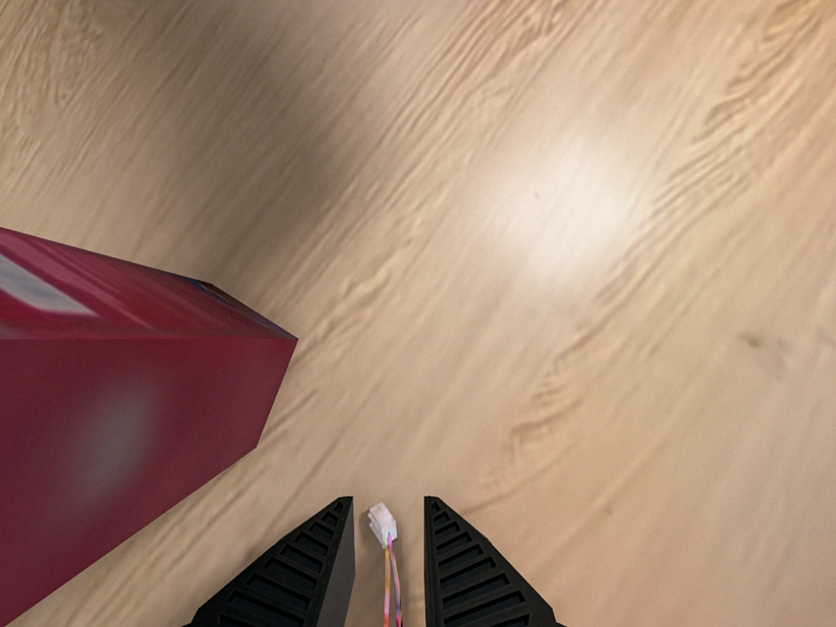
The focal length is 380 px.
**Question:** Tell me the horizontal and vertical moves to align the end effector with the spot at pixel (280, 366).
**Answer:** Translate 1.5 inches left and 1.9 inches up.

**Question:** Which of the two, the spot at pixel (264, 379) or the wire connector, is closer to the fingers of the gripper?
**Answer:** It would be the wire connector.

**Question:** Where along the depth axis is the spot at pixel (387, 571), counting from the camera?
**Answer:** Depth: 5.0 inches.

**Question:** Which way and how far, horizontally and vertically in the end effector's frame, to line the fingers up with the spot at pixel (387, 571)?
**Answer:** Move 0.1 inches left and 0.8 inches down.

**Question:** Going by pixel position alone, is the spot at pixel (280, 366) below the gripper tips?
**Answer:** No.

